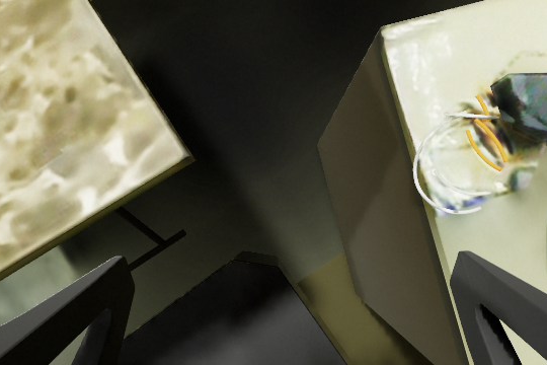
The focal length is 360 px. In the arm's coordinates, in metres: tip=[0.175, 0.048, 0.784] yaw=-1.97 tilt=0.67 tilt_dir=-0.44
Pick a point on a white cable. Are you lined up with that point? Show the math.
White cable: pixel (414, 170)
Going straight down, the gripper lands at: (277, 227)
Gap right in the image ≈ 0.136 m
Gap up in the image ≈ 0.064 m
Image right, in the arm's axes = (cos(yaw), sin(yaw)) = (cos(-1.97), sin(-1.97)) = (-0.389, -0.921)
Image up, in the arm's axes = (-sin(yaw), cos(yaw)) = (0.921, -0.389)
Move = gap right · image right + gap up · image up = 0.136 · (-0.389, -0.921) + 0.064 · (0.921, -0.389) = (0.006, -0.150) m
New position = tip + move = (0.175, 0.048) + (0.006, -0.150) = (0.181, -0.102) m
Length of the move = √(0.006² + (-0.150)²) = 0.150 m
Lined up (within 0.02 m)? 0.150 ≥ 0.02, so no
